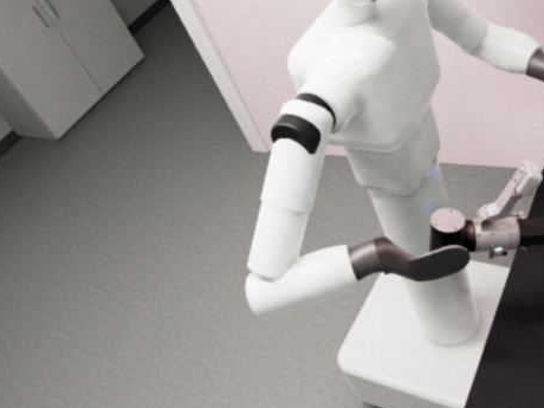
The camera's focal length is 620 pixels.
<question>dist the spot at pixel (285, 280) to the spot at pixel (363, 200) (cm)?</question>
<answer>163.9</answer>
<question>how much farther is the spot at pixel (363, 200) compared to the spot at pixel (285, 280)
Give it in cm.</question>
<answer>158.9</answer>
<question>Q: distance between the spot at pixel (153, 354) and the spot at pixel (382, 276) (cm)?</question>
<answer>105.1</answer>
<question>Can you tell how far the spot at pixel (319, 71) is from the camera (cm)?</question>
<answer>105.3</answer>
